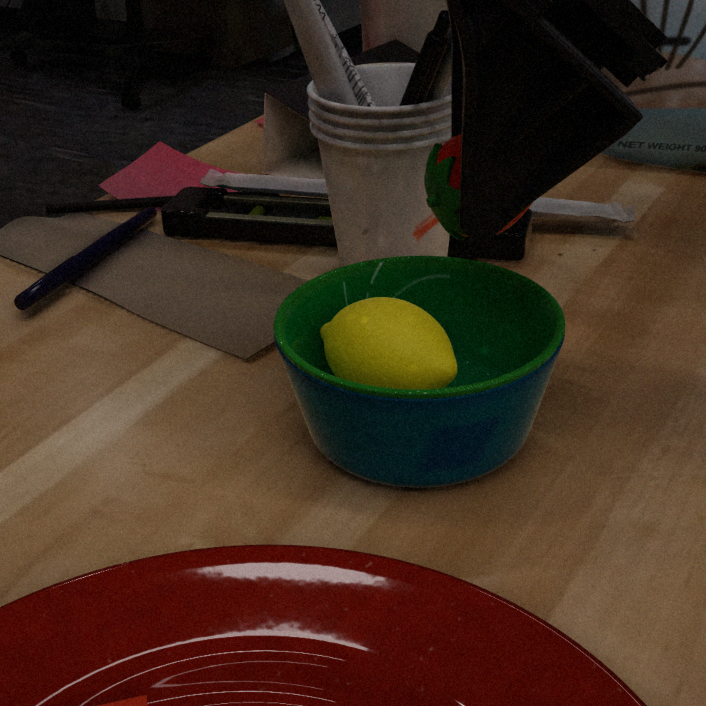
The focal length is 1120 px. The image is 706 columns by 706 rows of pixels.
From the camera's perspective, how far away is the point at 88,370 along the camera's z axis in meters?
0.542

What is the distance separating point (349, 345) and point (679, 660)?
17.4 cm

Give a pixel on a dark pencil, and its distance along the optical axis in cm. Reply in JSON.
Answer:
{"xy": [104, 205], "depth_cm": 71.1}

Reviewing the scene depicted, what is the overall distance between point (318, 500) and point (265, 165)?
0.371m

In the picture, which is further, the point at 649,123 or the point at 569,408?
the point at 649,123

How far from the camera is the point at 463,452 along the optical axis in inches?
17.00

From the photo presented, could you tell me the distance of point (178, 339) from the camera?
1.857ft

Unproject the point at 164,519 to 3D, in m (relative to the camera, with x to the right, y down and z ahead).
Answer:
(-0.074, 0.065, 0.438)

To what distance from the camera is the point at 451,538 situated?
1.384ft

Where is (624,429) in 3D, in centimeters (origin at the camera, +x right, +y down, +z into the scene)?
(11.7, 3.3, 48.1)

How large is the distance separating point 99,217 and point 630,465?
396mm

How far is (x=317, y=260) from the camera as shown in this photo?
642mm

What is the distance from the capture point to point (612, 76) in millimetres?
741

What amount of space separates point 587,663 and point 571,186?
0.451 metres

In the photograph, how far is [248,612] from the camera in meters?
0.363

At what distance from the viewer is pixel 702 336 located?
0.549 metres

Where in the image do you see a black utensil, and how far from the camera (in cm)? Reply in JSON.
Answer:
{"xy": [421, 72], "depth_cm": 51.8}

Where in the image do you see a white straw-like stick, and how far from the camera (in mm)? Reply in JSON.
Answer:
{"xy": [318, 35], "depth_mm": 520}

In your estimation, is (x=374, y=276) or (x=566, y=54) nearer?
(x=566, y=54)

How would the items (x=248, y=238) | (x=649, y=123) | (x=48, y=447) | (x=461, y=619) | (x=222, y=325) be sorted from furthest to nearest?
1. (x=649, y=123)
2. (x=248, y=238)
3. (x=222, y=325)
4. (x=48, y=447)
5. (x=461, y=619)
